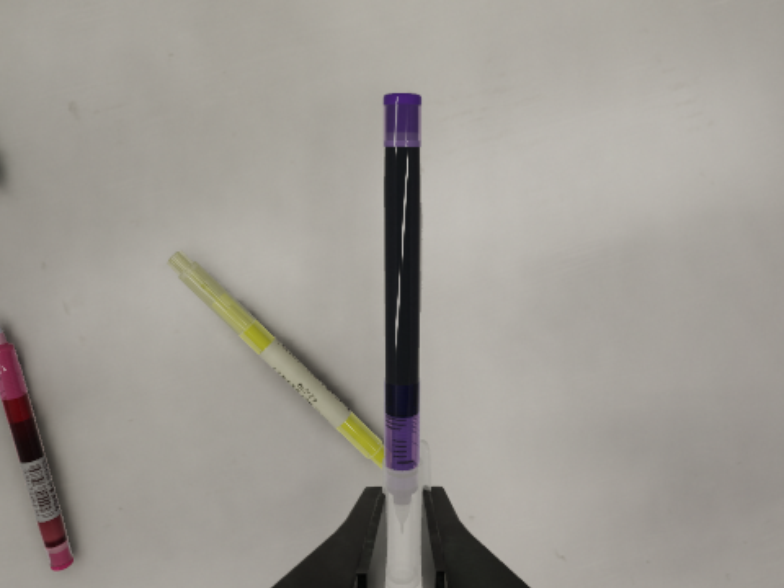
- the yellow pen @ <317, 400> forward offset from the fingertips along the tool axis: 83 millimetres
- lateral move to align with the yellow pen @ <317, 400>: Left: 39 millimetres
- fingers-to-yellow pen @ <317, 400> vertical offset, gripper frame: Up: 19 millimetres
